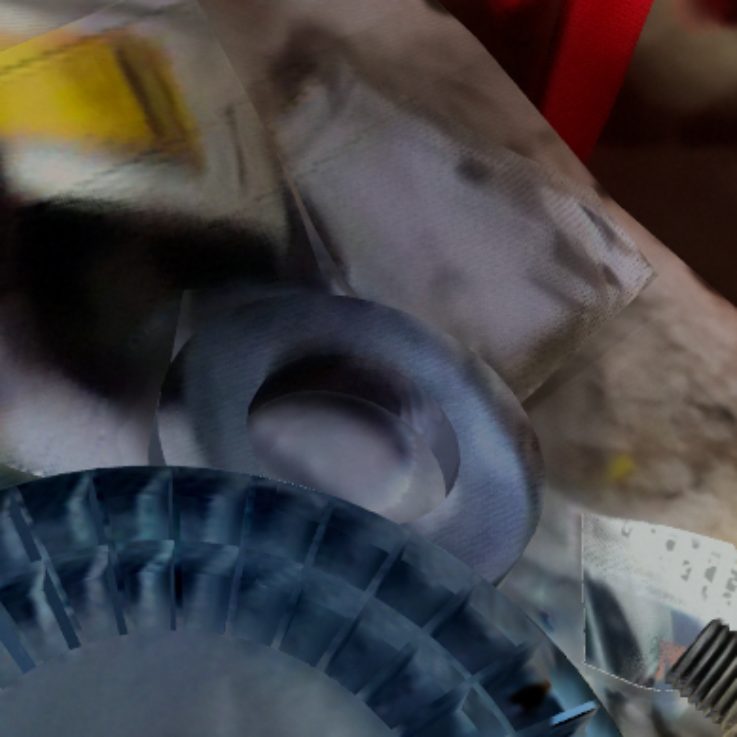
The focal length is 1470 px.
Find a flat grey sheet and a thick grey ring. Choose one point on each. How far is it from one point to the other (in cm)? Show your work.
Flat grey sheet: pixel (504, 228), depth ≈ 41.5 cm
Thick grey ring: pixel (446, 381), depth ≈ 36.6 cm
Offset across the image ≈ 4.8 cm
Depth offset = 41.5 - 36.6 = 4.9 cm
Straight-line distance = sqrt(offset across the image^2 + depth offset^2) = sqrt(4.8^2 + 4.9^2) = 6.9 cm
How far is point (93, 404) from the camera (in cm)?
35.6
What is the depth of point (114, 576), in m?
0.219
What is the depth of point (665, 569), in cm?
35.5
